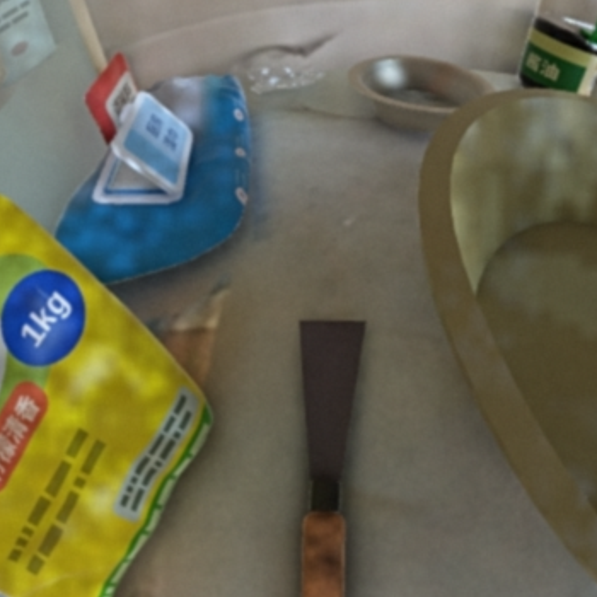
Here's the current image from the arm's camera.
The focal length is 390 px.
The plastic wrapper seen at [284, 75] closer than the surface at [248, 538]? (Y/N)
N
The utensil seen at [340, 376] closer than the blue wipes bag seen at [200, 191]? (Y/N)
Y
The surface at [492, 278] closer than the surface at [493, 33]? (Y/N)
Y
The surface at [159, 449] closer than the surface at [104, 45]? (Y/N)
Y
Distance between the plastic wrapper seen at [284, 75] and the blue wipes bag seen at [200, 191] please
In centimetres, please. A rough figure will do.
22 cm
